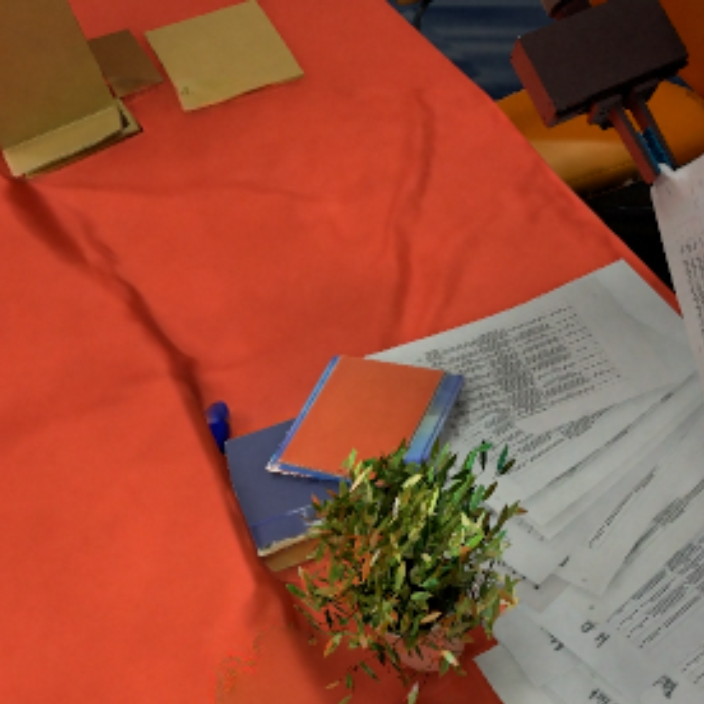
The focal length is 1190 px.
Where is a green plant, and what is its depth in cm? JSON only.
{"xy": [427, 618], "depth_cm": 104.7}
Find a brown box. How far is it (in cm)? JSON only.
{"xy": [29, 49], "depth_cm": 203.7}
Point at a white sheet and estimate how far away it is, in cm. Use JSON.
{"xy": [623, 292], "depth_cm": 150.6}
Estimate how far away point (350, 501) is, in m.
1.108
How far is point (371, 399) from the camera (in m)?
1.424
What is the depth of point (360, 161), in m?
1.864
